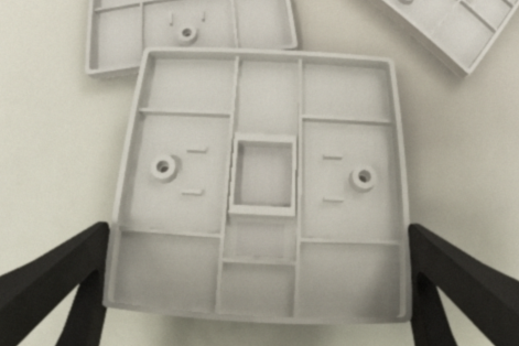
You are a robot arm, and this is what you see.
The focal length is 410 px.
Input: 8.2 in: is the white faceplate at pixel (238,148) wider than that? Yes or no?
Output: no
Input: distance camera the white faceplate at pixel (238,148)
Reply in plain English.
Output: In camera coordinates, the white faceplate at pixel (238,148) has a depth of 0.131 m.
